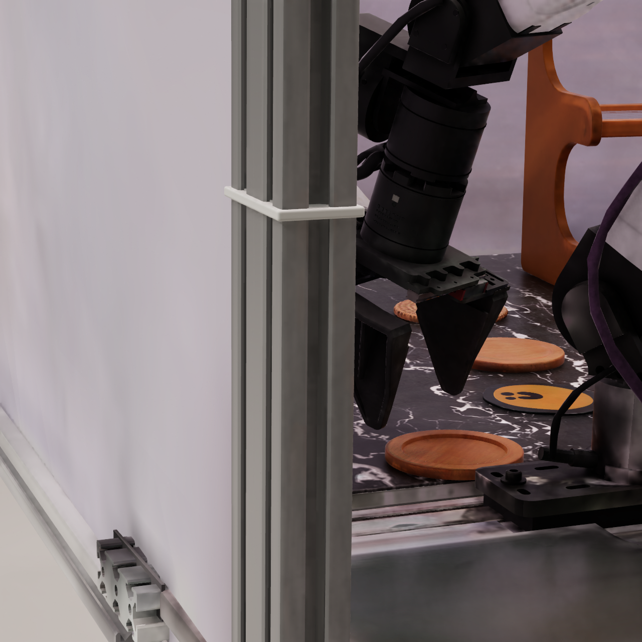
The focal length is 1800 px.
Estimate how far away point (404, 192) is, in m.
1.141
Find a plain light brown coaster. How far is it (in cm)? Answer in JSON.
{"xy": [553, 355], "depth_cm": 142.4}
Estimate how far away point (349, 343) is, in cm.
67.2
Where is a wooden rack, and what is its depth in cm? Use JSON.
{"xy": [567, 124], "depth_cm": 168.3}
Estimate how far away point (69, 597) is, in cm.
298.4
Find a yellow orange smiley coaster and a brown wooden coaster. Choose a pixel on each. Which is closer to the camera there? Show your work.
Yellow orange smiley coaster: pixel (516, 397), depth: about 132.1 cm
Brown wooden coaster: pixel (424, 450), depth: about 117.9 cm
Comparison: 117.9 < 132.1
Closer: brown wooden coaster
